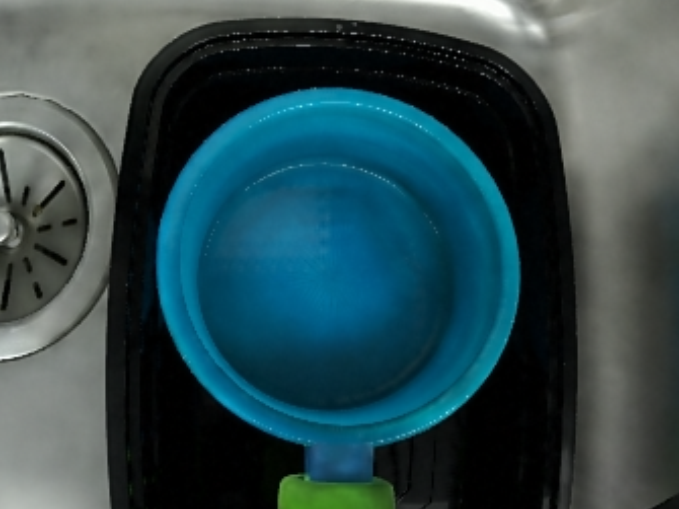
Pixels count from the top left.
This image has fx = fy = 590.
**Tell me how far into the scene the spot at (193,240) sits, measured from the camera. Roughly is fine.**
20 cm.

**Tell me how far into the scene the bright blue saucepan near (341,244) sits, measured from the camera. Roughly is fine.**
23 cm.

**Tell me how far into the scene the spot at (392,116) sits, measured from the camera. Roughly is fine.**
20 cm.

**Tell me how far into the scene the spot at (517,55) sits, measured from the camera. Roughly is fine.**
26 cm.

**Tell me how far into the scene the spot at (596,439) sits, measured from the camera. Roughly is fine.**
22 cm.

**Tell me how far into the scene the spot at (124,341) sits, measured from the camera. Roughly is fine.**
17 cm.

